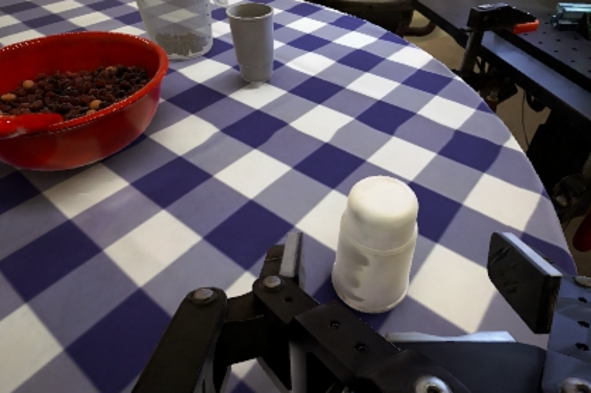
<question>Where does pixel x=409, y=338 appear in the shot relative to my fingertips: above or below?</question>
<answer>below</answer>
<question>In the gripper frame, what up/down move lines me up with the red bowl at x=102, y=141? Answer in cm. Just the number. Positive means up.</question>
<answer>2.4</answer>
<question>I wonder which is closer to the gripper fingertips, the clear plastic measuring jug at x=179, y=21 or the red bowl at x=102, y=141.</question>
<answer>red bowl</answer>
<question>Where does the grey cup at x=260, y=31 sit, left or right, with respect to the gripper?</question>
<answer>left</answer>
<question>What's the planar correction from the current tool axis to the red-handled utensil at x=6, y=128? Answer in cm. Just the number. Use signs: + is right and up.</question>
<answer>[-18.4, 4.5]</answer>
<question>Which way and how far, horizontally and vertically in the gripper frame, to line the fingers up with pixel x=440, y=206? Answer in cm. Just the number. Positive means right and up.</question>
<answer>[5.3, -2.0]</answer>
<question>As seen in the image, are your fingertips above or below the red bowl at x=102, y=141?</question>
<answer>below</answer>
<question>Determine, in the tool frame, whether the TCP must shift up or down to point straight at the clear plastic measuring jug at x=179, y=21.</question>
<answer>up</answer>
